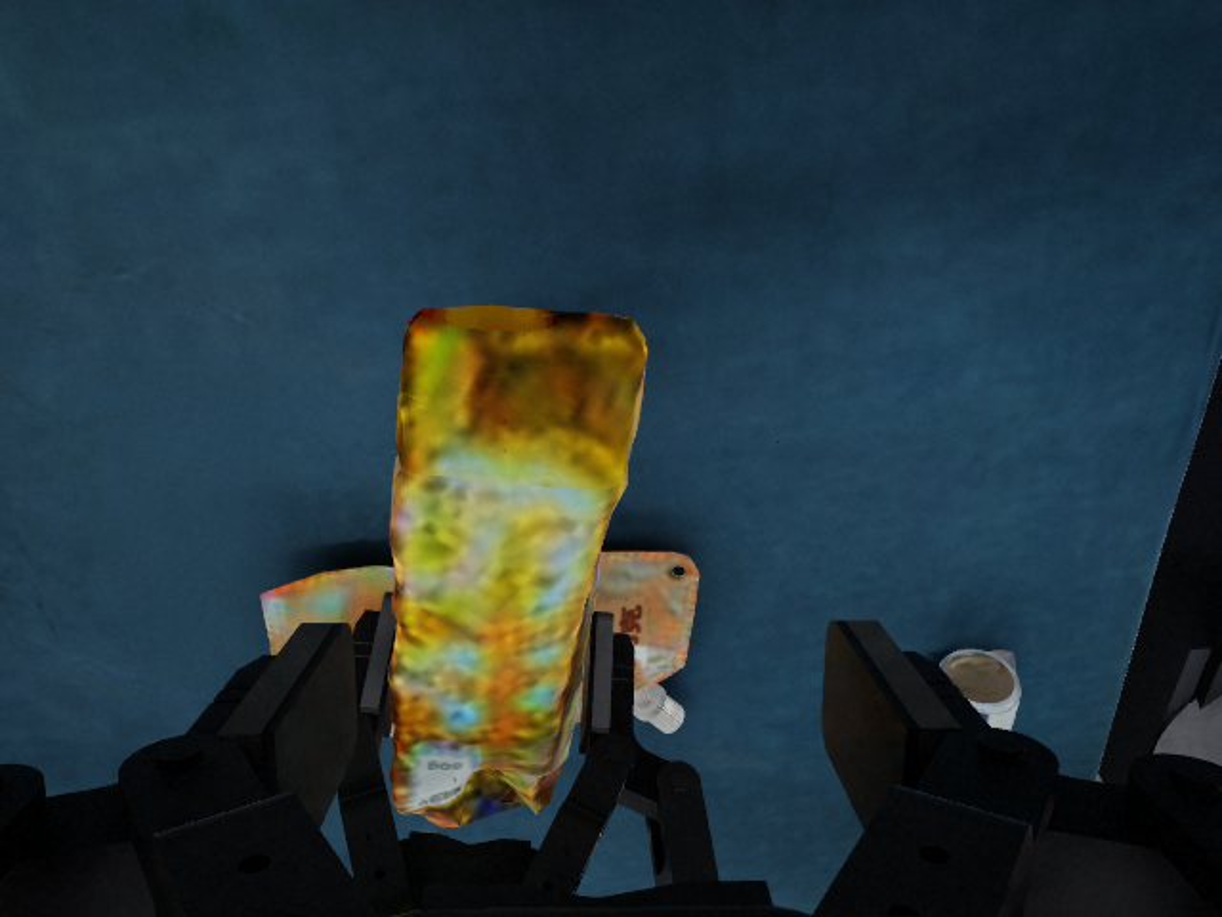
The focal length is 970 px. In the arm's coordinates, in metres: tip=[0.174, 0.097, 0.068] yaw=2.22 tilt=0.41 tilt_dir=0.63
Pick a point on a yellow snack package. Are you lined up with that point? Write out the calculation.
Yellow snack package: pixel (512, 658)
Where the gripper would land: (591, 360)
Error right in the picture ≈ -0.021 m
Error up in the picture ≈ -0.073 m
Picture right, in the arm's axes = (cos(yaw), sin(yaw)) = (cos(2.22), sin(2.22)) = (-0.605, 0.797)
Picture up, in the arm's axes = (-sin(yaw), cos(yaw)) = (-0.797, -0.605)
Move = error right · picture right + error up · picture up = -0.021 · (-0.605, 0.797) + (-0.073) · (-0.797, -0.605) = (0.071, 0.027) m
Goal = tip + move = (0.174, 0.097) + (0.071, 0.027) = (0.245, 0.124) m
Length of the move = √(0.071² + 0.027²) = 0.076 m
Lined up (within 0.02 m)? 0.076 ≥ 0.02, so no
